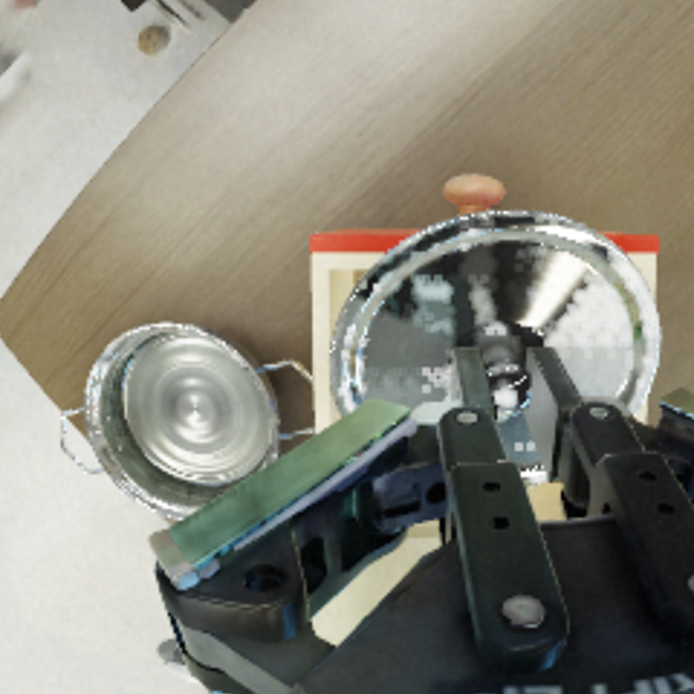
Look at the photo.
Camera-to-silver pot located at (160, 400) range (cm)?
30.7 cm

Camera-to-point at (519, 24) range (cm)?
25.0 cm

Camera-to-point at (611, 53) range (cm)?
24.8 cm

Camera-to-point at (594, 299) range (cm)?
15.7 cm

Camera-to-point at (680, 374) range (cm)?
27.7 cm

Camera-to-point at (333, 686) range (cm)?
6.8 cm

